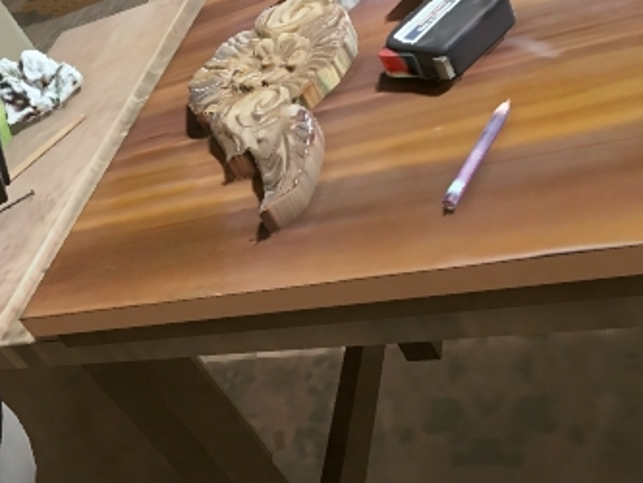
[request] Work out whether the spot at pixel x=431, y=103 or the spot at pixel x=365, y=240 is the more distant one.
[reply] the spot at pixel x=431, y=103
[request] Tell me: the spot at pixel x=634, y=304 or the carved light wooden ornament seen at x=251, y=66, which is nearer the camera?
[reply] the spot at pixel x=634, y=304
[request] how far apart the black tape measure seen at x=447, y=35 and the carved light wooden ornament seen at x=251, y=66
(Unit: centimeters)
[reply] 19.8 cm
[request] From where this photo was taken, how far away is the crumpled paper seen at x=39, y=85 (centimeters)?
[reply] 94.0 cm
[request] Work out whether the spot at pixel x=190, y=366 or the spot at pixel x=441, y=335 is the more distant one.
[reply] the spot at pixel x=190, y=366
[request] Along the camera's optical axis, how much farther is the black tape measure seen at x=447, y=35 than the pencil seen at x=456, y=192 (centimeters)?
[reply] 9.1 cm
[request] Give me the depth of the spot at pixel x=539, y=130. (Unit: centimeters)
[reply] 53.1 cm
